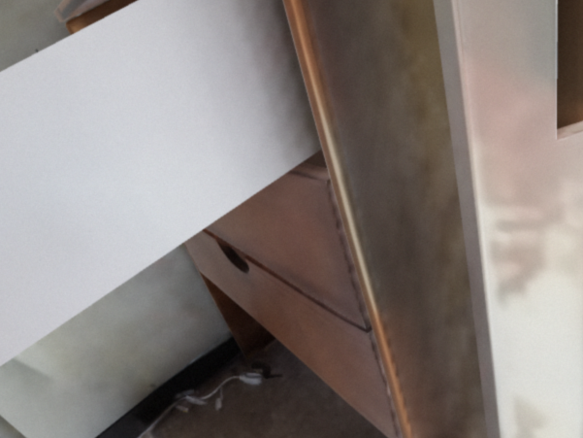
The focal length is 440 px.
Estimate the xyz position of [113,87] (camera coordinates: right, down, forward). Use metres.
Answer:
(-0.090, -0.065, 0.215)

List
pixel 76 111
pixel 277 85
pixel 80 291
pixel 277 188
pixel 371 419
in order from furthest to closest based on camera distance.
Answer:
pixel 371 419
pixel 277 188
pixel 277 85
pixel 80 291
pixel 76 111

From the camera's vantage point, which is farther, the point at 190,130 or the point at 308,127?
the point at 308,127

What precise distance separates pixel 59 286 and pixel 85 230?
0.114ft

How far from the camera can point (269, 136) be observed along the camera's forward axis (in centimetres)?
28.0

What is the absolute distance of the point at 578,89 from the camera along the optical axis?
240mm

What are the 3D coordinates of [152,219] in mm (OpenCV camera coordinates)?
(-82, 0, 248)

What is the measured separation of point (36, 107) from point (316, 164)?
481mm

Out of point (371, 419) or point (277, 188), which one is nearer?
point (277, 188)

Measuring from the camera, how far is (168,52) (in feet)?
0.75

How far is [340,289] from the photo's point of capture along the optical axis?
1.234 ft

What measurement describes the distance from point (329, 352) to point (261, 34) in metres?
0.35

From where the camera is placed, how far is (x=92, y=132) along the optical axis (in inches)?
8.47

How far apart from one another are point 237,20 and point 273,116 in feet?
0.19

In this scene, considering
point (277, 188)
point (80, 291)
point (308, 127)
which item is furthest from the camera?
point (277, 188)

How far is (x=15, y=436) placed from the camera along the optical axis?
0.91 metres

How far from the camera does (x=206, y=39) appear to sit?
9.37 inches

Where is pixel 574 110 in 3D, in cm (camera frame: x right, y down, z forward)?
(13.4, -5.1, 24.5)

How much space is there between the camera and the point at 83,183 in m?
0.22

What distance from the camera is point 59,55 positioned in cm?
19.7

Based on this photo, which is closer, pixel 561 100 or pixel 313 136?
pixel 561 100

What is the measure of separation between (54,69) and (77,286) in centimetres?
11.4

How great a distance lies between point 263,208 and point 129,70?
0.21 metres
